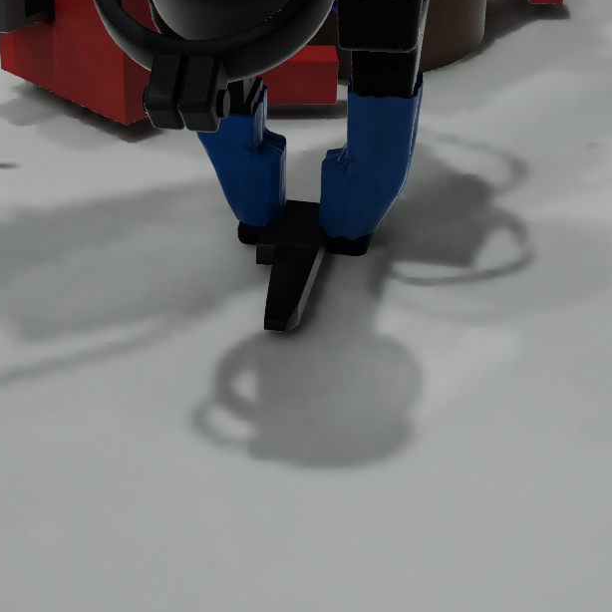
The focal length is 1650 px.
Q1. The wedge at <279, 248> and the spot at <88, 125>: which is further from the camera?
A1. the spot at <88, 125>

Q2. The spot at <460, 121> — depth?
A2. roughly 49.0 cm

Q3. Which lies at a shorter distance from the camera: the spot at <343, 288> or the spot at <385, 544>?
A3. the spot at <385, 544>

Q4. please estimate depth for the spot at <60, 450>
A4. roughly 35.0 cm

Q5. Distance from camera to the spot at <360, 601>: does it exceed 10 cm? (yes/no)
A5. yes

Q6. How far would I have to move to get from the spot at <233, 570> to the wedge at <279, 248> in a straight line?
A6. roughly 11.4 cm

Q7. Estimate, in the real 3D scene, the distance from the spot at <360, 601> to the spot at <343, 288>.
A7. roughly 11.4 cm

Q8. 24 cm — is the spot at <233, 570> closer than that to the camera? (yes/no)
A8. no

